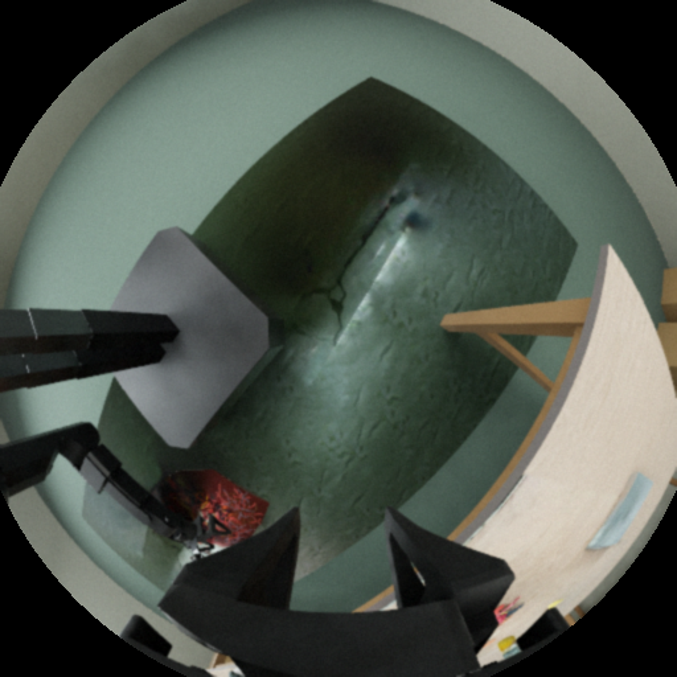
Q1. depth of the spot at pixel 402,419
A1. About 957 millimetres.

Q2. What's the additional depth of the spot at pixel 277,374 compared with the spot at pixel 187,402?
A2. About 241 millimetres.

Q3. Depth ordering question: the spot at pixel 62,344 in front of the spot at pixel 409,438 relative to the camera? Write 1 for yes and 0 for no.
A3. 1

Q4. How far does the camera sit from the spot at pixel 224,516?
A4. About 948 millimetres.

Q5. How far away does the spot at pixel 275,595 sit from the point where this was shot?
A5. About 64 millimetres.

